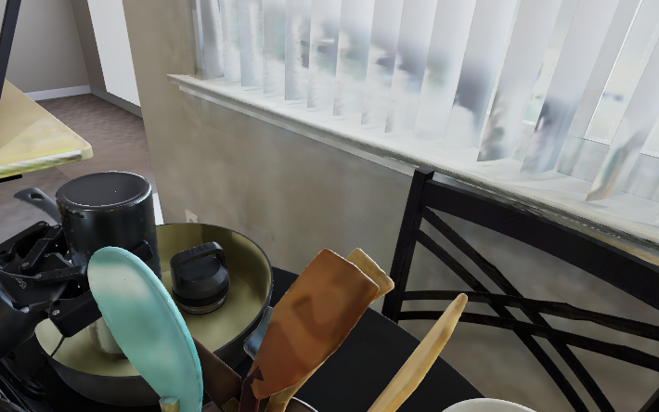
Operator: Tell me which of the brown wooden spatula near (290, 357) and the light wooden spatula near (424, 356) sits nearer to the lens.
Robot: light wooden spatula
Operator: Camera-to-turquoise utensil near (135, 302) range? Use inches. Leave out the unit.
Robot: 9.3
Operator: How far is the spot at (131, 191) from where the picture was taken? Use inches. Leave out the unit.
Robot: 15.5
Operator: From the camera, how far is the spot at (617, 292)? Use inches. Leave out the unit.
Robot: 24.9
Operator: The spot at (13, 162) is how far from the camera? Use inches. Leave out the unit.
Robot: 27.6
Operator: How far away from the viewer does the spot at (355, 379) sit? Use inches. Leave out the unit.
Robot: 18.5
Operator: Along the viewing direction, how far away is the spot at (187, 70)? Use inches. Leave out the unit.
Robot: 46.7
